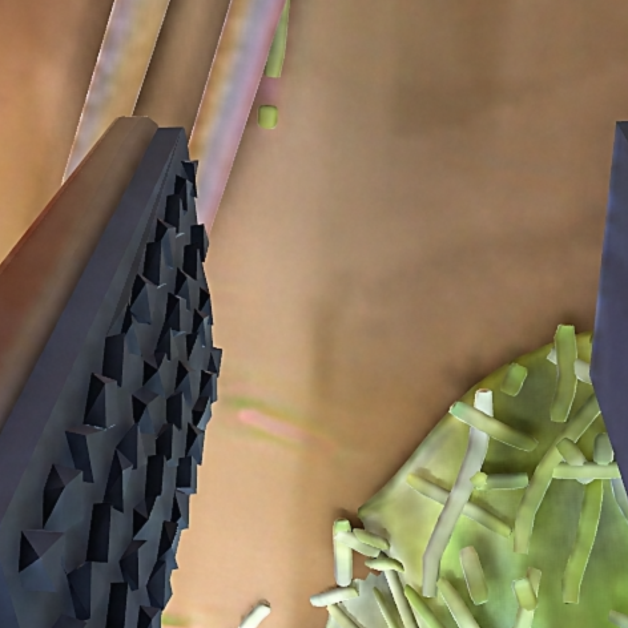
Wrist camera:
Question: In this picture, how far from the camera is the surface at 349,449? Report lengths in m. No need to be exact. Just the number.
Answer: 0.15

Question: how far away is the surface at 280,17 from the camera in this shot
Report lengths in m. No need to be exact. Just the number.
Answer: 0.12

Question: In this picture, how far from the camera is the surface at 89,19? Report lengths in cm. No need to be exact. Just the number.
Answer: 13

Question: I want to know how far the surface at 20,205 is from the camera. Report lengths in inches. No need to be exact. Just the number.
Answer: 6

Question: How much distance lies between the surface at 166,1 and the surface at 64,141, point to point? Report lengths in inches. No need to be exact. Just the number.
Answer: 1

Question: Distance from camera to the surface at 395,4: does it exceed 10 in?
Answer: no

